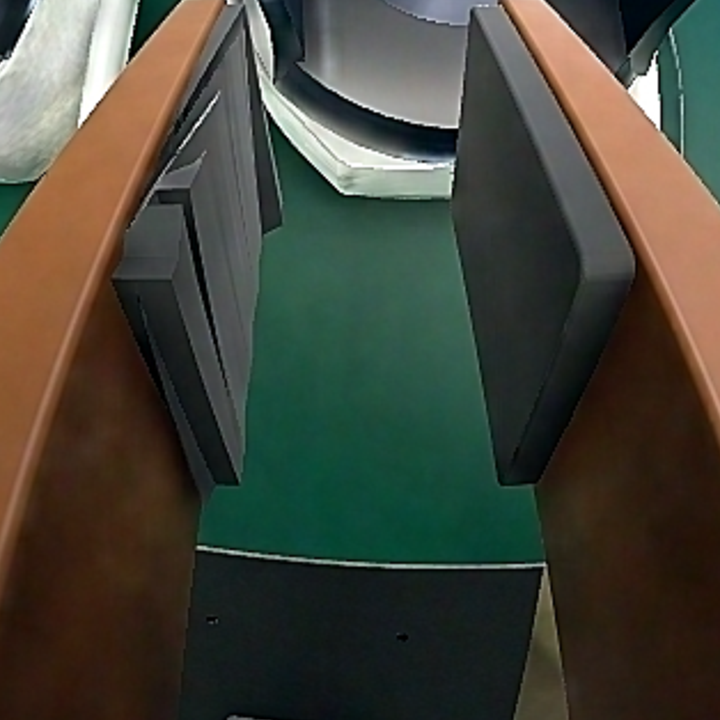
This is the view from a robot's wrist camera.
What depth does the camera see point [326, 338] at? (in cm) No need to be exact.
20 cm
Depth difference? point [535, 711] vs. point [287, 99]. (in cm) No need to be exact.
93 cm
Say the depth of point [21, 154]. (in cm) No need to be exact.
17 cm
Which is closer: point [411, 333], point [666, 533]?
Point [666, 533]
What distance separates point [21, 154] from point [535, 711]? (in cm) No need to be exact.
125 cm
